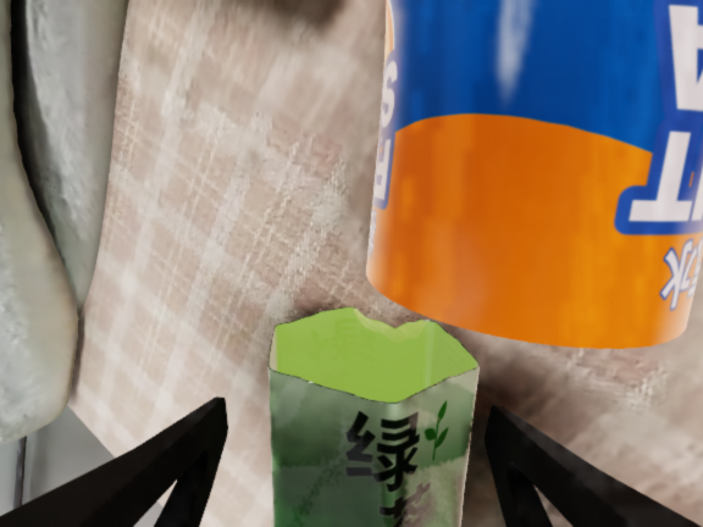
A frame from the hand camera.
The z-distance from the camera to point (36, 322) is 16.8 centimetres.
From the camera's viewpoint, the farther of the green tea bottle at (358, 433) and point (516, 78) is the green tea bottle at (358, 433).
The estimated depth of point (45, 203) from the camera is 15.3 centimetres.
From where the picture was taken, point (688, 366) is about 10.4 centimetres away.
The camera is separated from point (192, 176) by 14.8 centimetres.
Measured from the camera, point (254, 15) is 12.3 centimetres away.
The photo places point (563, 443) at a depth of 11.9 centimetres.
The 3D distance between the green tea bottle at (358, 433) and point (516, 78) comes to 7.4 centimetres.
